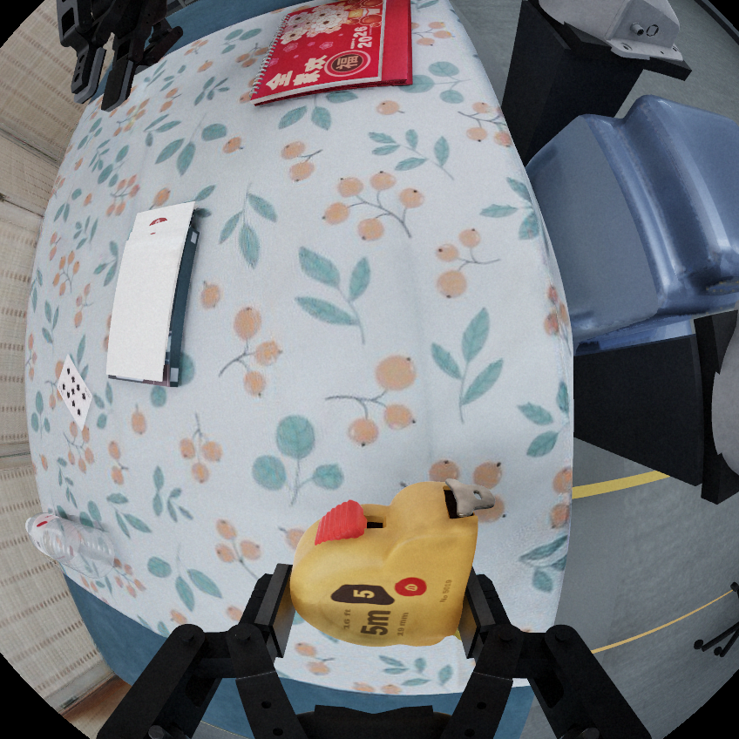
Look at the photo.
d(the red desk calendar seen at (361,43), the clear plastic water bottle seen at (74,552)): 25.3 inches
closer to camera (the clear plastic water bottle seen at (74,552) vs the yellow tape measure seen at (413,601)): The yellow tape measure
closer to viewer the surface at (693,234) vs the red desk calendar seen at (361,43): The surface at (693,234)
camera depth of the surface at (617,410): 13.6 inches
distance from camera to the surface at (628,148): 9.3 inches
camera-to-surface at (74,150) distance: 13.3 inches
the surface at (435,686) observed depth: 8.8 inches
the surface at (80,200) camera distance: 12.6 inches
